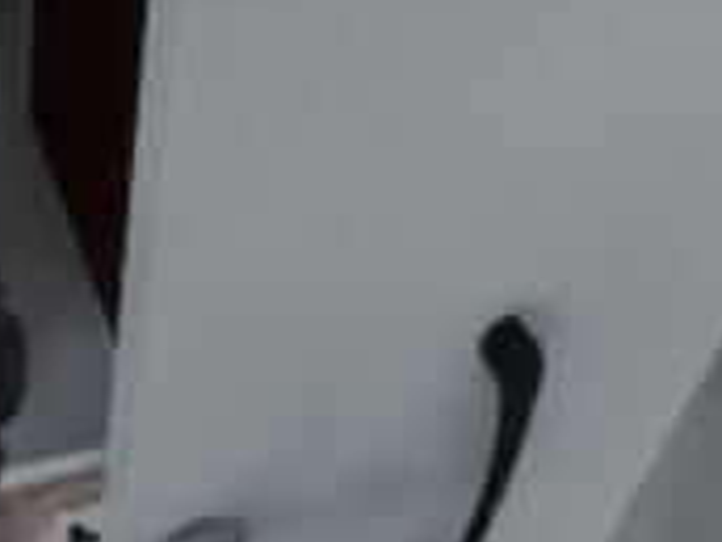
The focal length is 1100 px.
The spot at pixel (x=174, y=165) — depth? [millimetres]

177 millimeters

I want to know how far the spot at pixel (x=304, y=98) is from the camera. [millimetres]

179 millimeters

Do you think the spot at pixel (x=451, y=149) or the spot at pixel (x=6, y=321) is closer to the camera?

the spot at pixel (x=6, y=321)

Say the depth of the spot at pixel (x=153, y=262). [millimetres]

192 millimeters

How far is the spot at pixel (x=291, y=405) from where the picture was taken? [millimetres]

239 millimeters

